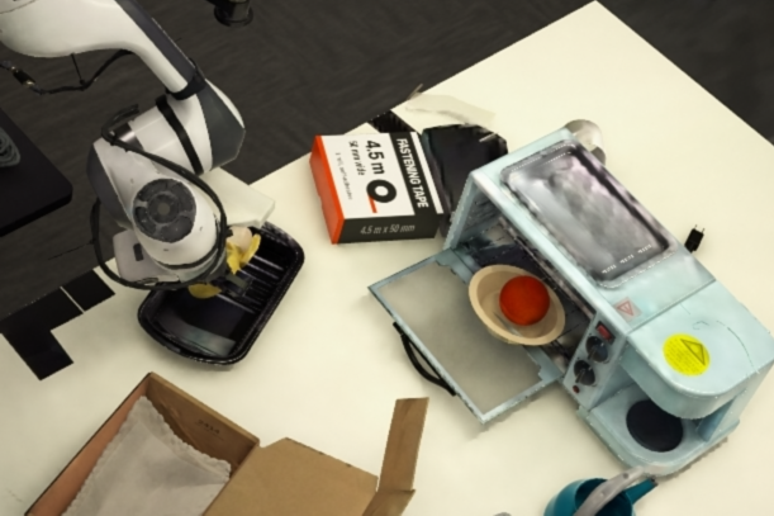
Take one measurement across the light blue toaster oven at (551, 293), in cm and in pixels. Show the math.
Actual size ≈ 47.6 cm
Opposite edges: (454, 216), (728, 434)
Size in pixels = √((728 - 454)² + (434 - 216)²) = 350 px
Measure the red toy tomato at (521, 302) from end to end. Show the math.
Actual size ≈ 6.8 cm
Opposite edges: (506, 318), (542, 282)
Size in pixels = √((542 - 506)² + (318 - 282)²) = 51 px
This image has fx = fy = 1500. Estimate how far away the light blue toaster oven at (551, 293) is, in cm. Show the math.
Depth = focal length × actual size / size in pixels = 1500 × 47.6 / 350 = 204.0 cm
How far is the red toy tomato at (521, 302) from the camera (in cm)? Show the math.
Depth = focal length × actual size / size in pixels = 1500 × 6.8 / 51 = 200.0 cm
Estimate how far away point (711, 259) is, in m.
2.31
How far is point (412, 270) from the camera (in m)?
2.08
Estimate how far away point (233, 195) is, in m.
1.82
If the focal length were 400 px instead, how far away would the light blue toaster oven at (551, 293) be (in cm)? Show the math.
Depth = focal length × actual size / size in pixels = 400 × 47.6 / 350 = 54.4 cm
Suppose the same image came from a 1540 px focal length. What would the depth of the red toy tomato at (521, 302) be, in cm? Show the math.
Depth = focal length × actual size / size in pixels = 1540 × 6.8 / 51 = 205.3 cm
